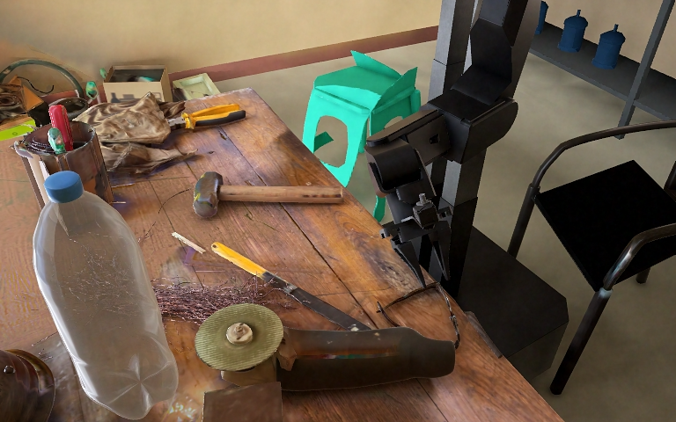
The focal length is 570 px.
How far does the green plastic stool at [382, 86] sit from the clear water bottle at [110, 278]?
A) 1.77 m B) 0.19 m C) 0.85 m D) 0.40 m
A
How far does the black chair at [598, 212] sit from the brown cloth rag at [143, 115]?
A) 1.25 m B) 1.77 m
A
How far does the surface at [569, 348] sit from the surface at [341, 367]?
A) 1.60 m B) 2.40 m C) 0.71 m D) 1.07 m
D
